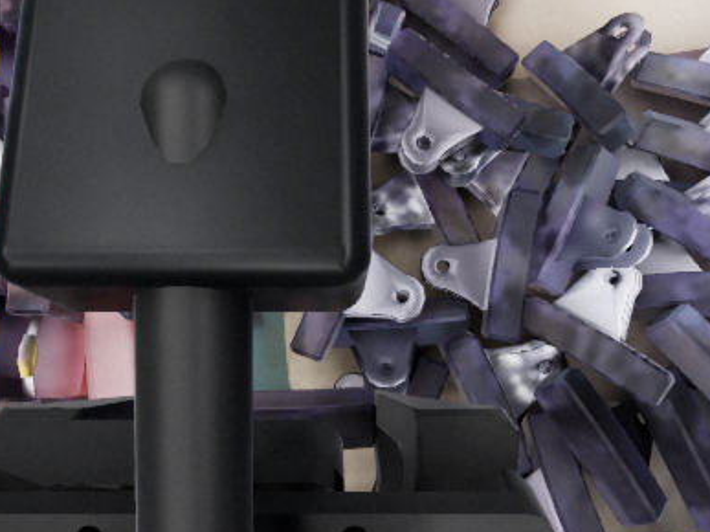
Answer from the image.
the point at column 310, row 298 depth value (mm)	75
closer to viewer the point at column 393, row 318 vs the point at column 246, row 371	point at column 246, row 371
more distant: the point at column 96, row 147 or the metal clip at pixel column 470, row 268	metal clip at pixel column 470, row 268
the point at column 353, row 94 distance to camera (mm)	71
